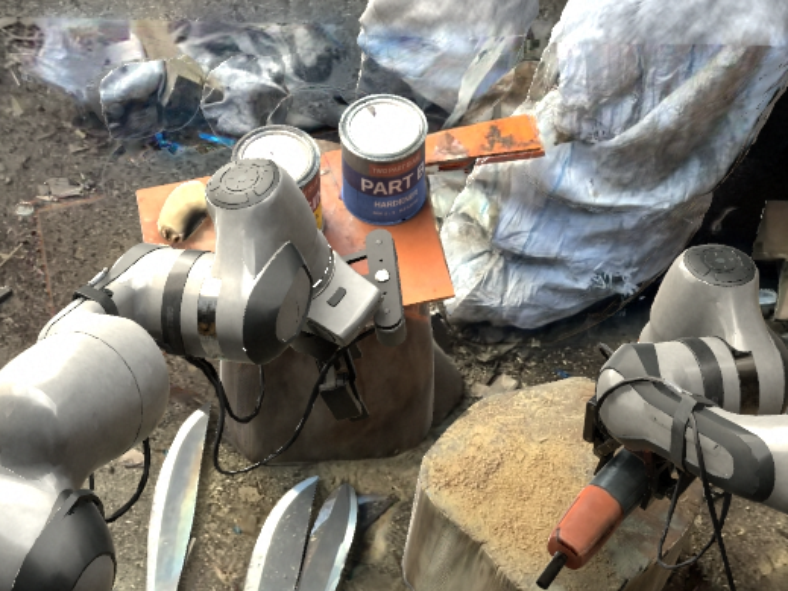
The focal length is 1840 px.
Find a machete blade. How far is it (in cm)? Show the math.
Pixel: (173, 479)
Opposite edges: (148, 532), (187, 539)
Apparent size = sqrt((187 - 148)^2 + (539 - 532)^2) = 40 px
Physical size: about 4.9 cm
Distance = focal length * physical size / apparent size = 1840 * 4.9 / 40 = 225.4 cm
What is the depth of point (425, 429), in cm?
232.1
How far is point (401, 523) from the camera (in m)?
2.252
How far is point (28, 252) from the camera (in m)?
2.491
